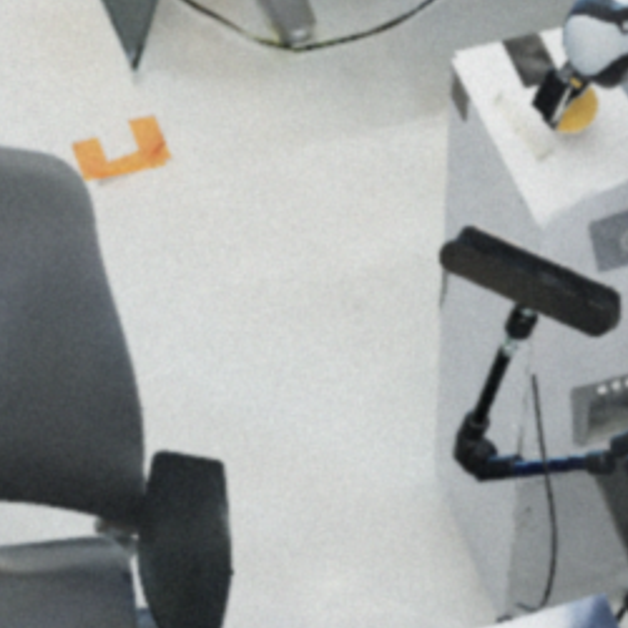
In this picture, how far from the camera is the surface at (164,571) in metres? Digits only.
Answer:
2.24
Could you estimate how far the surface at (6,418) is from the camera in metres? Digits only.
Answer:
2.47
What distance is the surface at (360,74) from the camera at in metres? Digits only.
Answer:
3.83
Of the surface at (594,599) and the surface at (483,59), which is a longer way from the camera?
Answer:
surface at (483,59)
